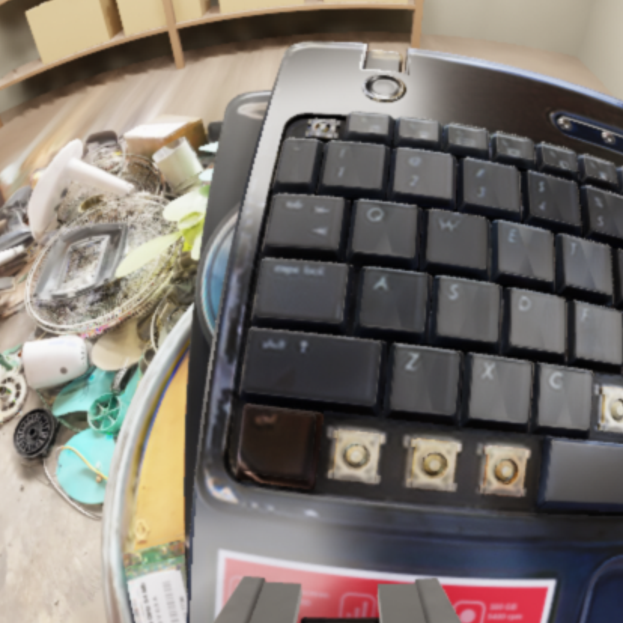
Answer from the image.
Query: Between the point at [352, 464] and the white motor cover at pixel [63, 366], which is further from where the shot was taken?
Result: the white motor cover at pixel [63, 366]
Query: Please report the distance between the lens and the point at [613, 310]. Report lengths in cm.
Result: roughly 9.6 centimeters
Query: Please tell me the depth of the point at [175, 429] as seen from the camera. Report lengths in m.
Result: roughly 0.166 meters
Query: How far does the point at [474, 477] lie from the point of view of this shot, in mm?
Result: roughly 92 millimeters
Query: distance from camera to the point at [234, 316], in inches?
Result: roughly 4.2 inches
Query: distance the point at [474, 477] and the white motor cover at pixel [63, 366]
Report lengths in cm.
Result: roughly 86.9 centimeters
